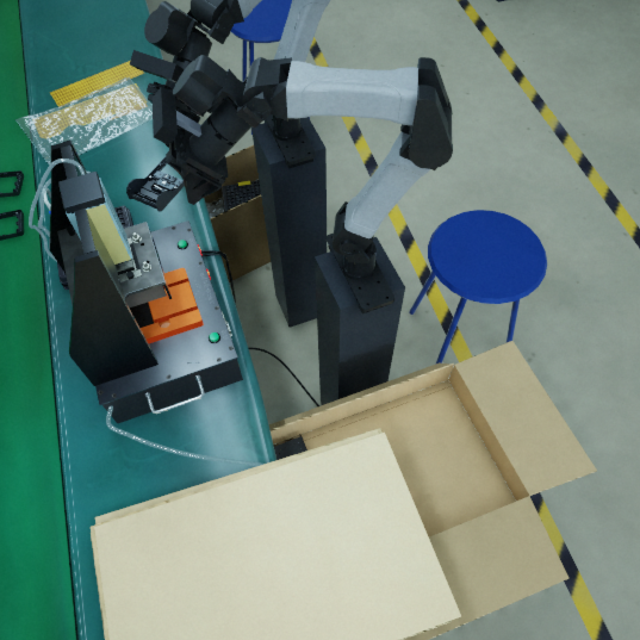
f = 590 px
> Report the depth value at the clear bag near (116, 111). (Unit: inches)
57.8 in
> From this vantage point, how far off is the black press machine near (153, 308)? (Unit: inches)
40.2 in
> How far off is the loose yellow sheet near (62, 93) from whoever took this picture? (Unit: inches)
59.7 in
